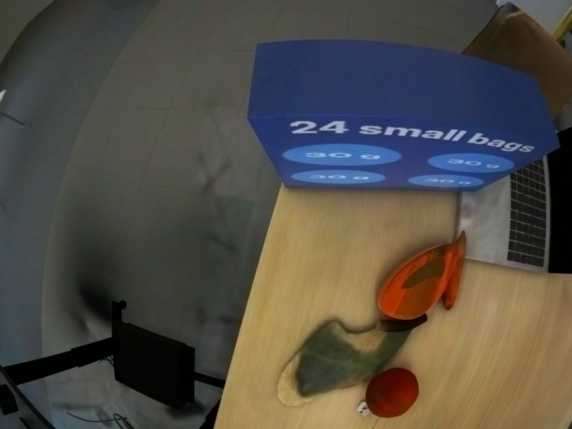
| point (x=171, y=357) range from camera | 1130 mm. |
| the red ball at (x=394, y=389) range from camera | 247 mm. |
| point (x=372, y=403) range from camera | 253 mm. |
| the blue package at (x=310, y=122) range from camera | 180 mm. |
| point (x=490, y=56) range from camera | 586 mm. |
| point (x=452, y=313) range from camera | 305 mm. |
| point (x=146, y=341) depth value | 1164 mm. |
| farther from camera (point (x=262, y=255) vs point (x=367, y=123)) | Point (x=262, y=255). |
